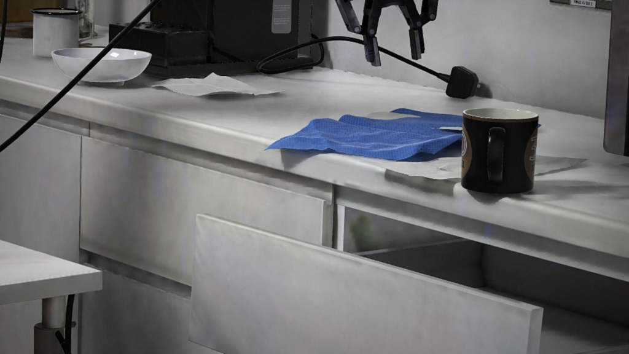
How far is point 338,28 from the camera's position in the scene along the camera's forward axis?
352.0 cm

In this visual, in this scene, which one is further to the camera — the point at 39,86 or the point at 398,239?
the point at 39,86

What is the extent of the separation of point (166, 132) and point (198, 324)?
1.552ft

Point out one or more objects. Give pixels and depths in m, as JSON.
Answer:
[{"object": "black power plug", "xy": [461, 86], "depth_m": 3.203}, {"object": "blue cloth", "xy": [399, 140], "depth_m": 2.729}, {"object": "white napkin", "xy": [545, 162], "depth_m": 2.607}, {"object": "white mug", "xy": [64, 32], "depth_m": 3.534}, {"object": "white paper towel", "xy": [417, 169], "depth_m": 2.526}, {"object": "dark mug", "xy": [511, 142], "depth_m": 2.374}]

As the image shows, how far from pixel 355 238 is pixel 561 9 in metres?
0.620

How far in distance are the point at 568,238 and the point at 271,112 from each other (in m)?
0.787

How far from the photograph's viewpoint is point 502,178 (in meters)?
2.382

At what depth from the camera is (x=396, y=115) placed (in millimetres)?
2955

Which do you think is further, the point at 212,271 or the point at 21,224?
the point at 21,224

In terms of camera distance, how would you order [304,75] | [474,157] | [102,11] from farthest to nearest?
[102,11] → [304,75] → [474,157]

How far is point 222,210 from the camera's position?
284.4 cm

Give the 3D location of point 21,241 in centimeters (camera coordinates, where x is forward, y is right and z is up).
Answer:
(329.4, -47.9, -10.6)

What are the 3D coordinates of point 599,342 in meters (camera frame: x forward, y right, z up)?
(2.506, 0.353, -0.206)

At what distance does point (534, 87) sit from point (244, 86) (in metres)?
0.466

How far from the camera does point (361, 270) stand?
2.274 meters

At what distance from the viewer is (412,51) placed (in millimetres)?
2509

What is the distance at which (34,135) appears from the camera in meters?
3.232

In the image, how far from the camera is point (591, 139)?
2845mm
